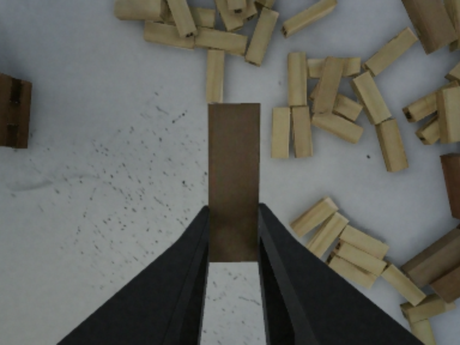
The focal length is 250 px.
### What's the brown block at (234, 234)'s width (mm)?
22

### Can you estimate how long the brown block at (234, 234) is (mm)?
70

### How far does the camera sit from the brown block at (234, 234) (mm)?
109

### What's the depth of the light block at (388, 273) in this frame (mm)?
258

